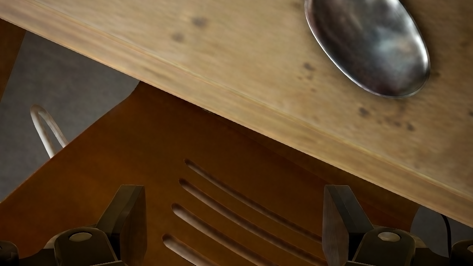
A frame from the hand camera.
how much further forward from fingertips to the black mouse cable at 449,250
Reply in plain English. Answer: Along the tool axis, the black mouse cable at 449,250 sits beyond the tool tip by 0.27 m.
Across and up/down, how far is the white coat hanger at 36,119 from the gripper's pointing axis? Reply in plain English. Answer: Aligning the claw with the white coat hanger at 36,119 in the gripper's frame takes 0.14 m to the left and 0.02 m down.
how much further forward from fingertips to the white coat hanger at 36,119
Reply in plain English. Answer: Along the tool axis, the white coat hanger at 36,119 sits beyond the tool tip by 0.23 m.
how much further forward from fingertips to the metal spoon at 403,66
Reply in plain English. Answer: Along the tool axis, the metal spoon at 403,66 sits beyond the tool tip by 0.08 m.
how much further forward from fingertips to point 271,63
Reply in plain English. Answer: Along the tool axis, point 271,63 sits beyond the tool tip by 0.09 m.
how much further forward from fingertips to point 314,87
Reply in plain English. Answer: Along the tool axis, point 314,87 sits beyond the tool tip by 0.09 m.
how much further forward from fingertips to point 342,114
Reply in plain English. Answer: Along the tool axis, point 342,114 sits beyond the tool tip by 0.09 m.
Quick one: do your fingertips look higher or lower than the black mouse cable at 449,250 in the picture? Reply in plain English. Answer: In the picture, the fingertips appear higher than the black mouse cable at 449,250.
